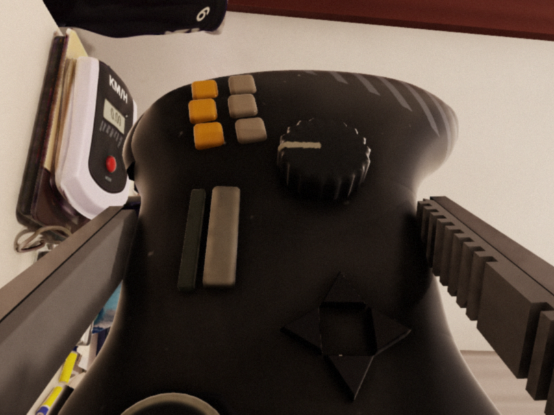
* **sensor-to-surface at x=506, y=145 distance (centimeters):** 98.9
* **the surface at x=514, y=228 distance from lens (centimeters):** 94.1
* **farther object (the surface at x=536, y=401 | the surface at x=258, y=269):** surface at x=536, y=401
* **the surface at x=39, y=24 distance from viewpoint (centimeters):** 38.8
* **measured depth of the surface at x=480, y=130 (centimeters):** 99.0
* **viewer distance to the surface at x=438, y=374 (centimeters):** 7.3
